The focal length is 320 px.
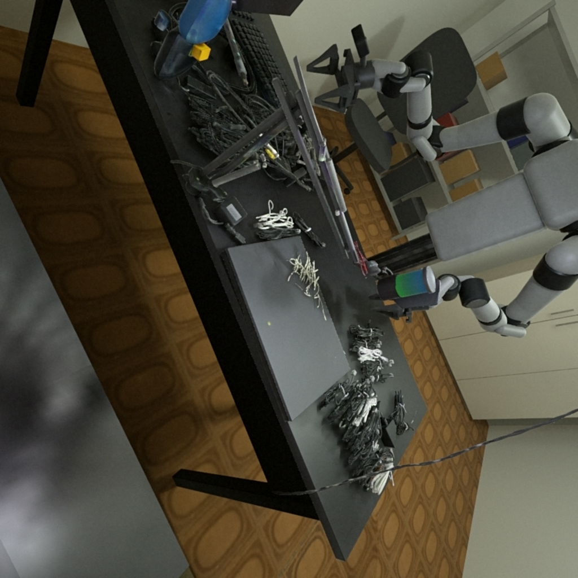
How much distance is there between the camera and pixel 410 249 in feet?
3.968

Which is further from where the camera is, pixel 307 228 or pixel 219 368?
pixel 219 368

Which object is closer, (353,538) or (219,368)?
(353,538)

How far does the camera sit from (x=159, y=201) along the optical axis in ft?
2.542

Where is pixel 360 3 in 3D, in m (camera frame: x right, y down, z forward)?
(0.409, -1.639, 1.837)

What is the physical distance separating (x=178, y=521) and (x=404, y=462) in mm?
1637

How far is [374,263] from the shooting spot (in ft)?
2.165

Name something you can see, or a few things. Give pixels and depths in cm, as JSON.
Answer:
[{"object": "closed dark grey laptop", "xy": [290, 329], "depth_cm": 68.9}, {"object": "black power adapter", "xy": [227, 213], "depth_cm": 64.7}]

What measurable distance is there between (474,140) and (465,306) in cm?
47.2

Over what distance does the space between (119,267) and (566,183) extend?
1.394m

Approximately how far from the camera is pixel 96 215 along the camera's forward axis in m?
1.199

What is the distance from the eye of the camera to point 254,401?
743mm

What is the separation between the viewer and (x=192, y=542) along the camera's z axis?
1108 mm

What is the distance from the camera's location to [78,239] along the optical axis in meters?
1.133

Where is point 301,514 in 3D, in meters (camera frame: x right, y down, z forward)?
(0.028, 0.512, 0.727)

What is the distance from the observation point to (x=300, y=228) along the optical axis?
85.3 cm

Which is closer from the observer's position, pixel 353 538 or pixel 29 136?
pixel 353 538

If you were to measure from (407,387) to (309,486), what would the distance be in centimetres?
51.2
